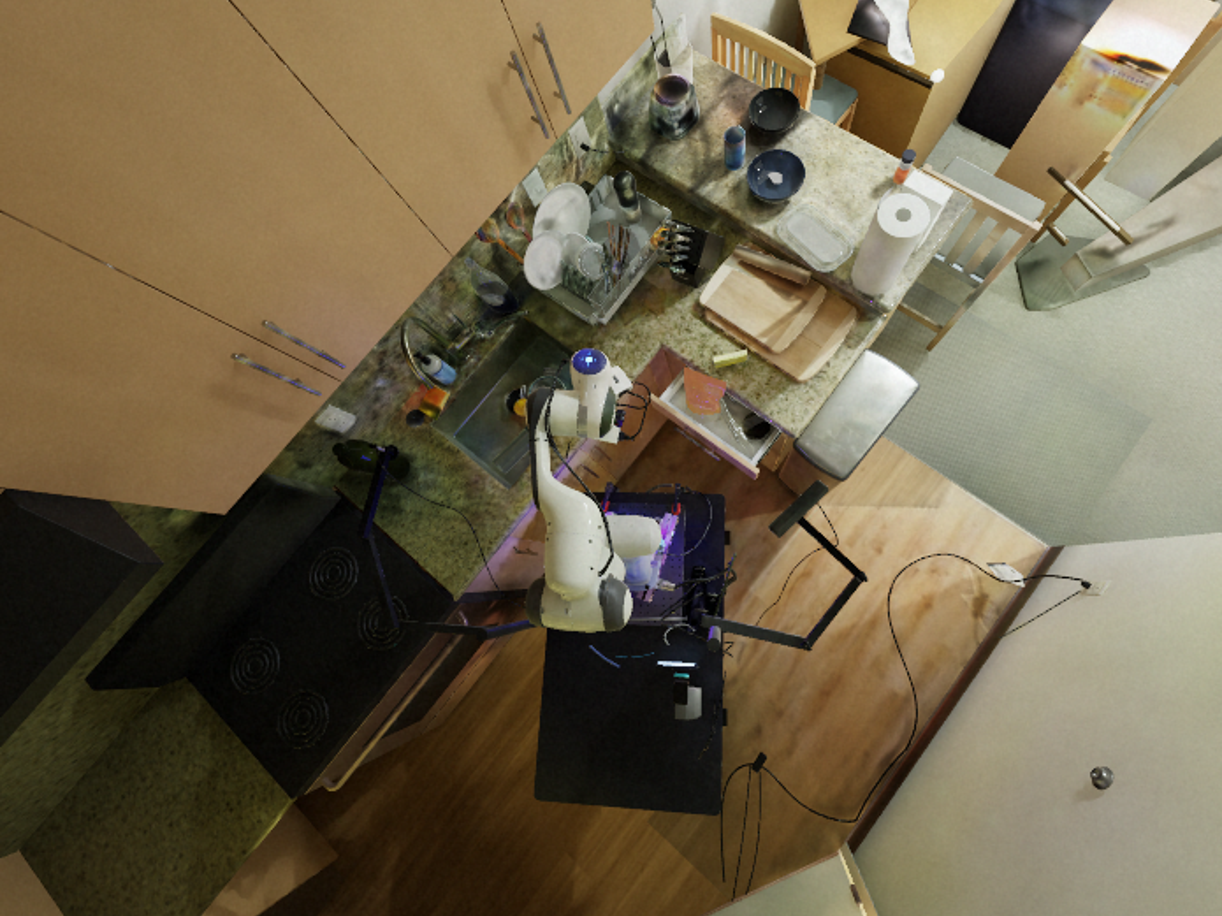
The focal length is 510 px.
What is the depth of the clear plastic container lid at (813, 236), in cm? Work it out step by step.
True span: about 24.9 cm
Edge pixels: (786, 213), (842, 261)
Span in pixels = sqrt((842 - 786)^2 + (261 - 213)^2) = 74 px
Distance = focal length * true span / span in pixels = 510 * 24.9 / 74 = 171.6 cm
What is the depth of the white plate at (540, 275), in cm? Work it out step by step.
True span: about 19.4 cm
Edge pixels: (547, 230), (547, 290)
Span in pixels = 290 - 230 = 60 px
Distance = focal length * true span / span in pixels = 510 * 19.4 / 60 = 164.9 cm
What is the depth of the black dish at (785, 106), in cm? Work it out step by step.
True span: about 17.4 cm
Edge pixels: (749, 110), (800, 110)
Span in pixels = 800 - 749 = 51 px
Distance = focal length * true span / span in pixels = 510 * 17.4 / 51 = 174.0 cm
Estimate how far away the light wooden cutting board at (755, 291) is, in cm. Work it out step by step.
True span: about 36.7 cm
Edge pixels: (719, 267), (806, 325)
Span in pixels = sqrt((806 - 719)^2 + (325 - 267)^2) = 105 px
Distance = focal length * true span / span in pixels = 510 * 36.7 / 105 = 178.3 cm
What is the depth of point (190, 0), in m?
0.65
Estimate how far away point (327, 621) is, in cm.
167.9
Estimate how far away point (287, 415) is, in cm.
112.5
